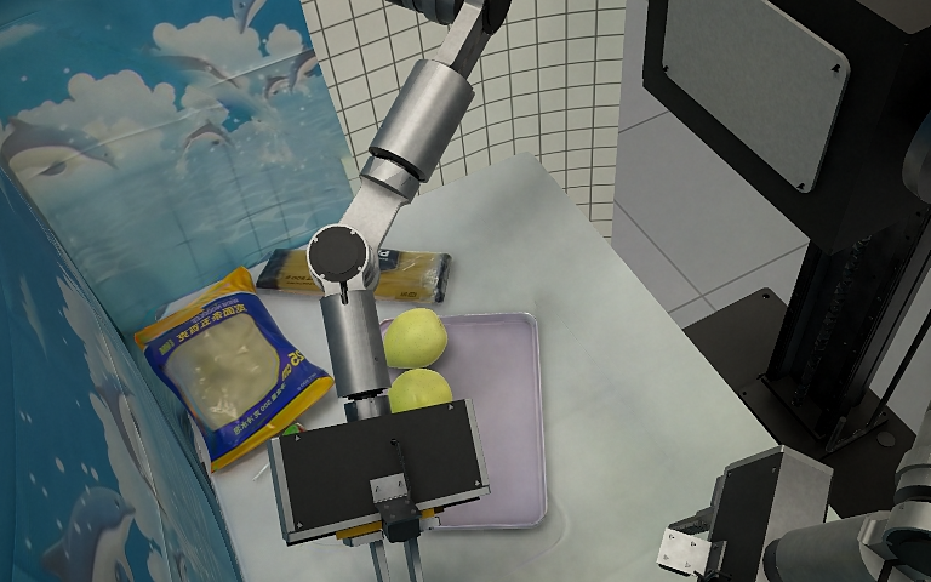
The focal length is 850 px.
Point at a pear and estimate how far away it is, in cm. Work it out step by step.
Location: (420, 327)
Edge pixels: (384, 338), (447, 338)
Size in pixels = 447 − 384 = 63 px
Real size ≈ 7.9 cm
Depth = focal length × real size ÷ size in pixels = 850 × 7.9 ÷ 63 = 106.6 cm
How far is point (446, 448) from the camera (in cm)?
67.0
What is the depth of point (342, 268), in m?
0.685
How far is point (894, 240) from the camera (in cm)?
108.9
